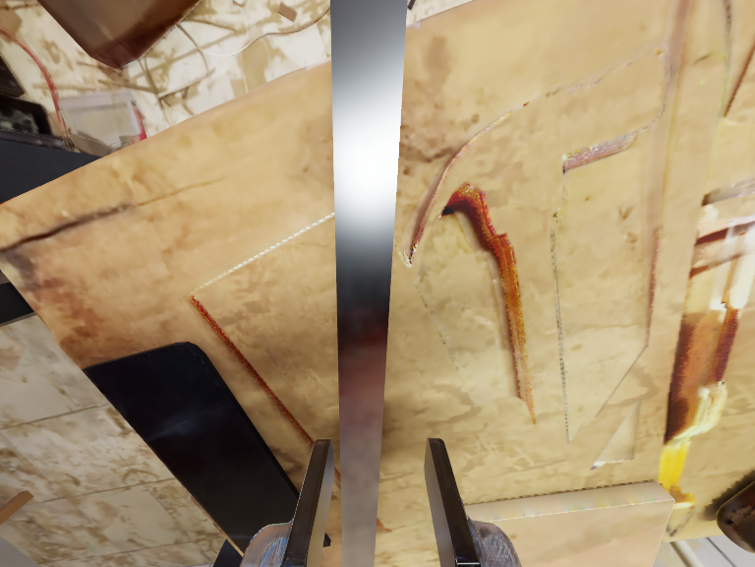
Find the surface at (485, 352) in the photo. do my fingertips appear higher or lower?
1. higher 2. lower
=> 2
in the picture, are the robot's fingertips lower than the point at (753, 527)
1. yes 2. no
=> 2
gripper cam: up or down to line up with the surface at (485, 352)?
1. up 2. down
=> 1
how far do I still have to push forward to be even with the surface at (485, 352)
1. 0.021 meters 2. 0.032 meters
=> 2
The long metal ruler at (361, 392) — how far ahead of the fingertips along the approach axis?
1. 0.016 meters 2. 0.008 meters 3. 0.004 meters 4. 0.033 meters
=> 4
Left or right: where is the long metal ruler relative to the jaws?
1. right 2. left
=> 2
